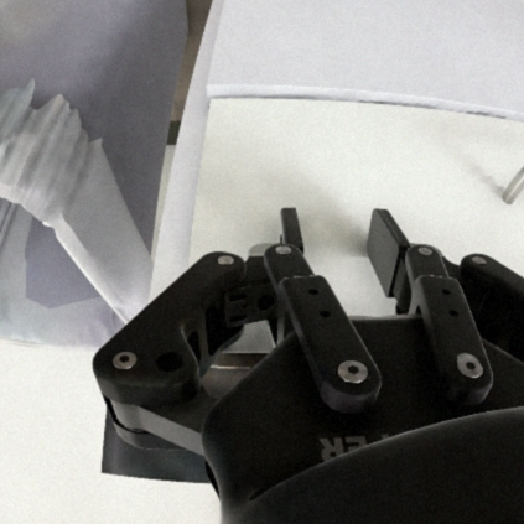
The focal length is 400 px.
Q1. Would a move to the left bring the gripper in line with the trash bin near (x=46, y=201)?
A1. yes

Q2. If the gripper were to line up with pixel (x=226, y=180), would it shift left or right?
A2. left

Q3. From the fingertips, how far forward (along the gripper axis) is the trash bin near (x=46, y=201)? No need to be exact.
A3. 7 cm

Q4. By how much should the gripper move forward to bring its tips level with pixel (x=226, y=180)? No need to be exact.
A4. 3 cm

